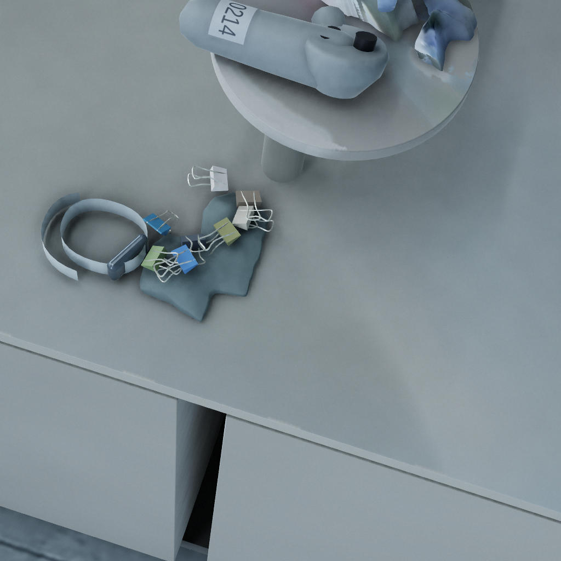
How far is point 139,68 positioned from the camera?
1.054 m

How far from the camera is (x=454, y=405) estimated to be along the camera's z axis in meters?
0.960

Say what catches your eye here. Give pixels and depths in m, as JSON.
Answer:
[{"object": "binder clip", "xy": [241, 220], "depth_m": 0.984}, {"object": "grey smartwatch", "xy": [138, 253], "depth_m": 0.972}, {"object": "grey cylinder", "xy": [269, 38], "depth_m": 0.875}]

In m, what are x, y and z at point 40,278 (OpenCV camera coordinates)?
(-0.178, -0.001, 0.975)

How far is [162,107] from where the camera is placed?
1.041 metres

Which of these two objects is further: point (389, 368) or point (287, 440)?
point (287, 440)

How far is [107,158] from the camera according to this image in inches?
40.12

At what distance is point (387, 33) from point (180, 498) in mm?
630

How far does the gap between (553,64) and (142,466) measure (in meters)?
0.524

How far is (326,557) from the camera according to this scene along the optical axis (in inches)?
52.76

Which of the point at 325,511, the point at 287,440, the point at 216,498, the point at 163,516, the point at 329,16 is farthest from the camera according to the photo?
the point at 163,516

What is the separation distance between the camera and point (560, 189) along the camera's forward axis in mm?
1040

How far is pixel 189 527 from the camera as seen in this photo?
63.80 inches

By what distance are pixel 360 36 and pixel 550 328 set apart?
277 mm

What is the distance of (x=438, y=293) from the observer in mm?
995

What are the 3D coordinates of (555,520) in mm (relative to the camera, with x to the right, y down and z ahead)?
(212, 185, 1012)

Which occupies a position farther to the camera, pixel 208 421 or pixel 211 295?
pixel 208 421

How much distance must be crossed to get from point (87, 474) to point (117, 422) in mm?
219
